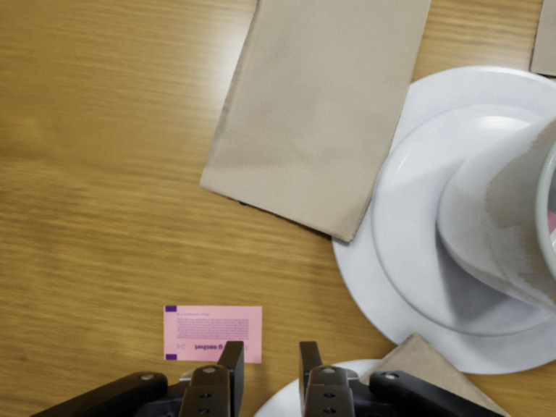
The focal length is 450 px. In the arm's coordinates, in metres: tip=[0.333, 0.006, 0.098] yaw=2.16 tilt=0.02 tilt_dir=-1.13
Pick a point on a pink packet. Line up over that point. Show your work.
Pink packet: pixel (182, 330)
Spot straight below the gripper: (276, 318)
Gap right in the picture ≈ -0.059 m
Gap up in the picture ≈ -0.007 m
Picture right, in the arm's axes = (cos(yaw), sin(yaw)) = (cos(2.16), sin(2.16)) = (-0.556, 0.831)
Picture up, in the arm's axes = (-sin(yaw), cos(yaw)) = (-0.831, -0.556)
Move = gap right * picture right + gap up * picture up = -0.059 * (-0.556, 0.831) + (-0.007) * (-0.831, -0.556) = (0.039, -0.045) m
Goal = tip + move = (0.333, 0.006) + (0.039, -0.045) = (0.372, -0.039) m
Distance to move = sqrt(0.039^2 + (-0.045)^2) = 0.060 m
Lined up before the move (within 0.02 m)? 0.060 >= 0.02, so no
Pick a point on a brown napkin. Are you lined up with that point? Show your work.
Brown napkin: pixel (357, 57)
Spot straight below the gripper: (276, 318)
Gap right in the picture ≈ 0.051 m
Gap up in the picture ≈ 0.162 m
Picture right, in the arm's axes = (cos(yaw), sin(yaw)) = (cos(2.16), sin(2.16)) = (-0.556, 0.831)
Picture up, in the arm's axes = (-sin(yaw), cos(yaw)) = (-0.831, -0.556)
Move = gap right * picture right + gap up * picture up = 0.051 * (-0.556, 0.831) + 0.162 * (-0.831, -0.556) = (-0.163, -0.048) m
Goal = tip + move = (0.333, 0.006) + (-0.163, -0.048) = (0.170, -0.042) m
Distance to move = sqrt((-0.163)^2 + (-0.048)^2) = 0.170 m
Lined up (within 0.02 m)? 0.170 >= 0.02, so no
